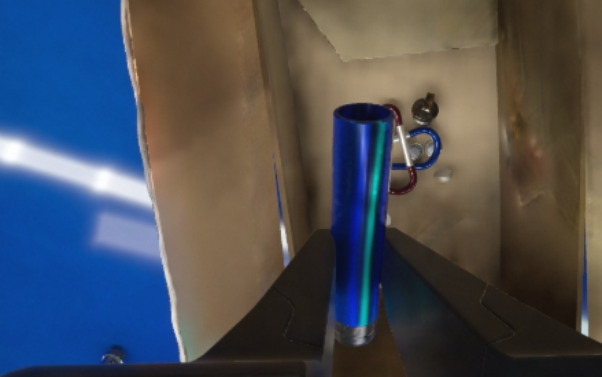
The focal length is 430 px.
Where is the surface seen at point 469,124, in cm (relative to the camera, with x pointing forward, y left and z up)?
(21.0, -8.4, 3.2)

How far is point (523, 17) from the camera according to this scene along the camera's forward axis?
170 mm

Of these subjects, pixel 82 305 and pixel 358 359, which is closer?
pixel 358 359

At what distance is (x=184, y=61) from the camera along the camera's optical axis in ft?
0.394

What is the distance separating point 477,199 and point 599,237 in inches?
2.62

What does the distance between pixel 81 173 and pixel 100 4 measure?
0.088m

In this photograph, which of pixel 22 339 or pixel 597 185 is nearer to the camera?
pixel 597 185

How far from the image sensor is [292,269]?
0.082 meters

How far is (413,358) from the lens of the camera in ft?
0.280

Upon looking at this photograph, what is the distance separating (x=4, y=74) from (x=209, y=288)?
170mm

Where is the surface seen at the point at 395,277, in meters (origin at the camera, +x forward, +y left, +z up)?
(0.092, -0.020, -0.019)

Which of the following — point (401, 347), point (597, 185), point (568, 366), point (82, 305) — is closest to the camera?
point (568, 366)

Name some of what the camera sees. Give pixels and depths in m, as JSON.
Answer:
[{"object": "dark red carabiner clip", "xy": [406, 191], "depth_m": 0.211}, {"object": "blue carabiner clip", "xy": [427, 163], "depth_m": 0.209}, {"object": "blue laser pointer", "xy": [362, 220], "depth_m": 0.093}]

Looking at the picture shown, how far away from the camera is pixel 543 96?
16.6 cm

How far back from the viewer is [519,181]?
0.652 feet

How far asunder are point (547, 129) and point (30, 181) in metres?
0.252

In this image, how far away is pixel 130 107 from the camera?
217 mm

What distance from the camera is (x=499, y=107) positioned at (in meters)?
0.204
